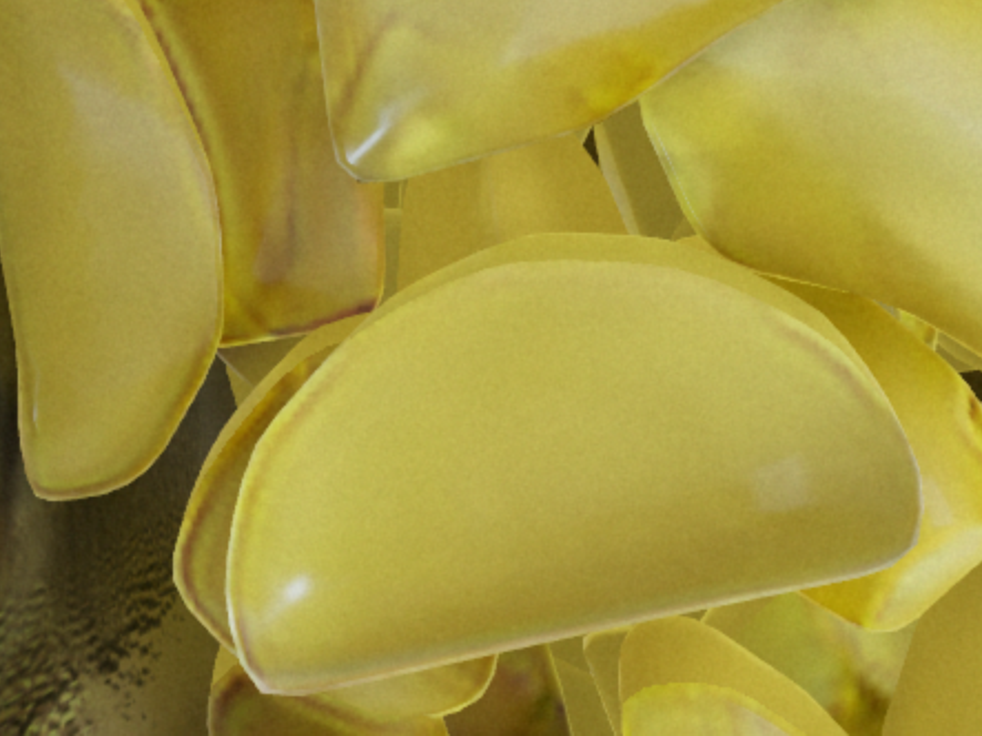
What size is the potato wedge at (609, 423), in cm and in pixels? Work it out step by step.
Physical size ~ 4.8 cm
Opposite edges: (237, 503), (868, 369)
Size in the image = sqrt((868 - 237)**2 + (503 - 369)**2) = 645 px
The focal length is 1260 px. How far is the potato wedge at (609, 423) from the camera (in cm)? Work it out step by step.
Depth = focal length * physical size / size in the image = 1260 * 4.8 / 645 = 9.4 cm
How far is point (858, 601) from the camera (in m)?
0.11
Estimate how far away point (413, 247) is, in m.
0.12
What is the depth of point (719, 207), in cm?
10.4
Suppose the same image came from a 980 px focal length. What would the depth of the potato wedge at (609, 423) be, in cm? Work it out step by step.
Depth = focal length * physical size / size in the image = 980 * 4.8 / 645 = 7.3 cm
